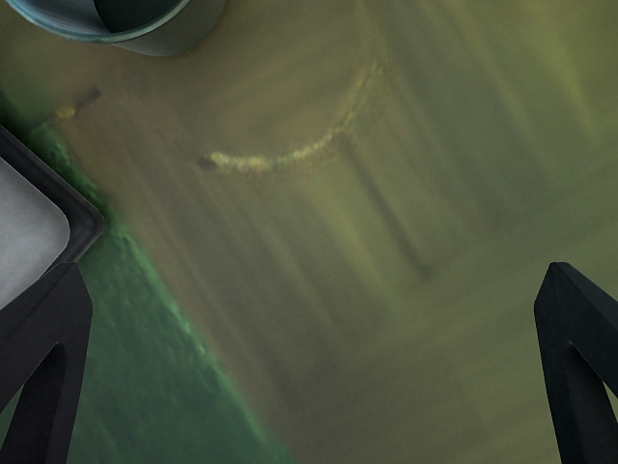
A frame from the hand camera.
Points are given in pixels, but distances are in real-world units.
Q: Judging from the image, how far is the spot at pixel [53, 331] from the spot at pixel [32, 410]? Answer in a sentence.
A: It comes to 1.5 cm.
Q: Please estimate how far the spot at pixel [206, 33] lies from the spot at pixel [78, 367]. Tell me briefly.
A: About 76.4 cm.
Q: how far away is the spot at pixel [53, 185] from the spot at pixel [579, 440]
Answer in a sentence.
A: My estimate is 76.8 cm.
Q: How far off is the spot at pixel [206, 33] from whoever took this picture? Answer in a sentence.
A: Its depth is about 81.5 cm.
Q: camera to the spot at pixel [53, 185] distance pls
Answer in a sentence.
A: It's about 77.0 cm away.
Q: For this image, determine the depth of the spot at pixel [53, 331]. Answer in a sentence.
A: I'd say 10.4 cm.
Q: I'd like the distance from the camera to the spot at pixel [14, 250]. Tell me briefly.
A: Approximately 68.3 cm.
